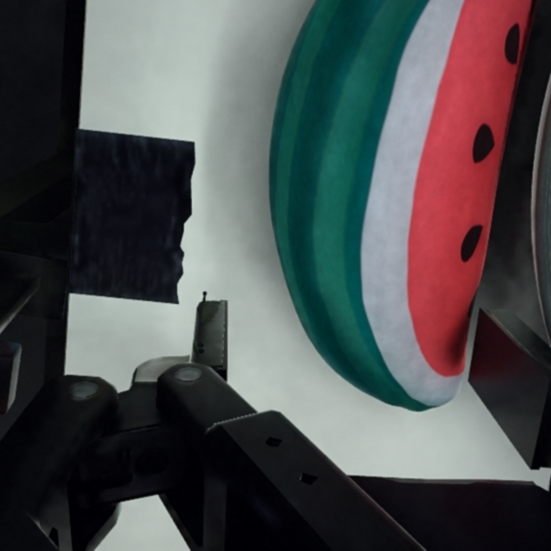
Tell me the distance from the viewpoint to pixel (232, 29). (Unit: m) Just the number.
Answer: 0.17
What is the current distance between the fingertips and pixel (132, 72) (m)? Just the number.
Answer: 0.09
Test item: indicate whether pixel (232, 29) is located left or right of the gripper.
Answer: left
